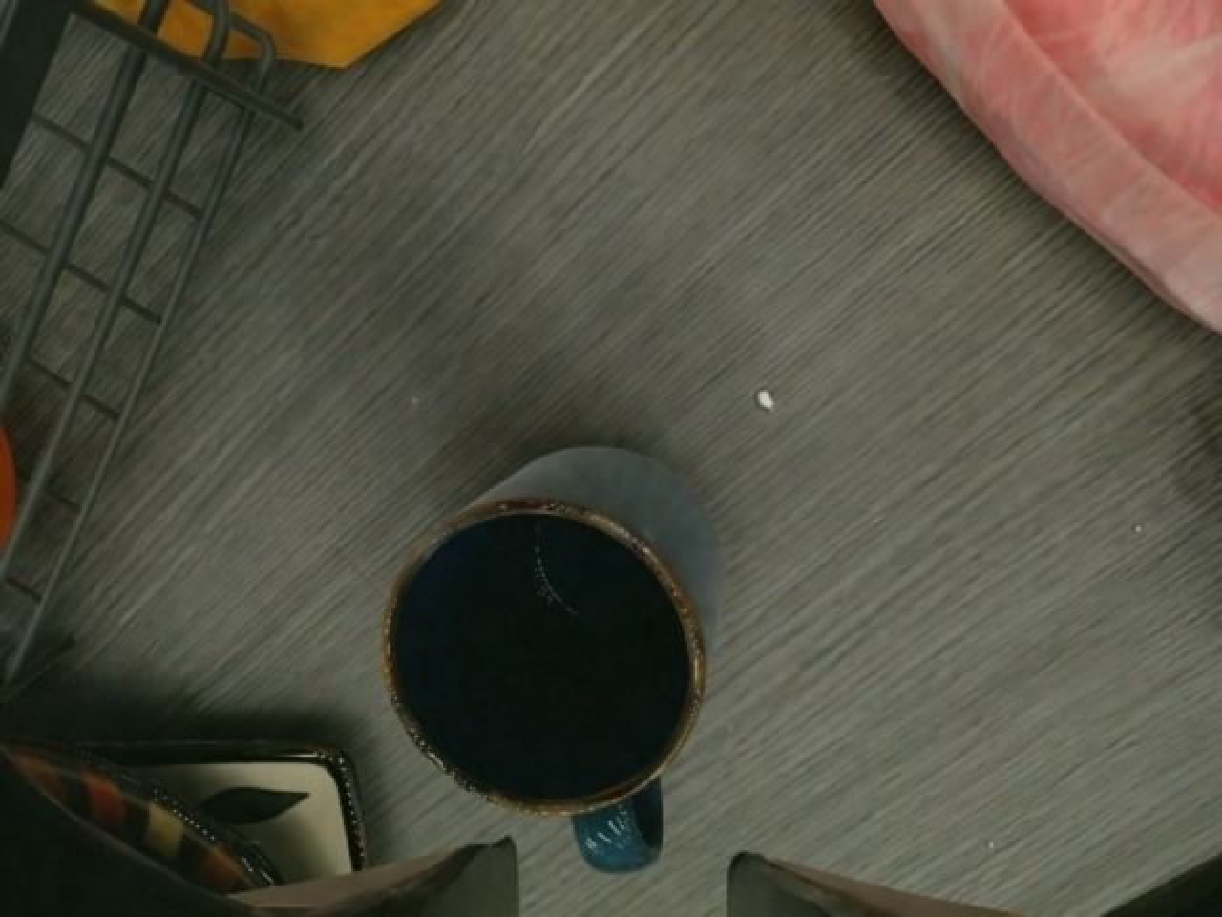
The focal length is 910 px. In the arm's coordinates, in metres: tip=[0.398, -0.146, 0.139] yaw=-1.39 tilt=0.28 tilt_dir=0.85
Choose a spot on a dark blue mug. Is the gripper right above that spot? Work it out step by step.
Dark blue mug: at (545, 646)
Going straight down, the gripper lands at: (700, 548)
Gap right in the picture ≈ -0.041 m
Gap up in the picture ≈ -0.030 m
Picture right, in the arm's axes = (cos(yaw), sin(yaw)) = (cos(-1.39), sin(-1.39)) = (0.180, -0.984)
Picture up, in the arm's axes = (-sin(yaw), cos(yaw)) = (0.984, 0.180)
Move = gap right * picture right + gap up * picture up = -0.041 * (0.180, -0.984) + (-0.030) * (0.984, 0.180) = (-0.037, 0.035) m
Target = tip + move = (0.398, -0.146) + (-0.037, 0.035) = (0.361, -0.111) m
Length of the move = sqrt((-0.037)^2 + 0.035^2) = 0.051 m
Lined up (within 0.02 m)? 0.051 >= 0.02, so no
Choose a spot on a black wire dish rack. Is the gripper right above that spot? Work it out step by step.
Black wire dish rack: at (20, 29)
Going straight down, the gripper lands at: (700, 548)
Gap right in the picture ≈ -0.094 m
Gap up in the picture ≈ 0.098 m
Picture right, in the arm's axes = (cos(yaw), sin(yaw)) = (cos(-1.39), sin(-1.39)) = (0.180, -0.984)
Picture up, in the arm's axes = (-sin(yaw), cos(yaw)) = (0.984, 0.180)
Move = gap right * picture right + gap up * picture up = -0.094 * (0.180, -0.984) + 0.098 * (0.984, 0.180) = (0.080, 0.110) m
Target = tip + move = (0.398, -0.146) + (0.080, 0.110) = (0.478, -0.036) m
Length of the move = sqrt(0.080^2 + 0.110^2) = 0.136 m
Lined up (within 0.02 m)? 0.136 >= 0.02, so no
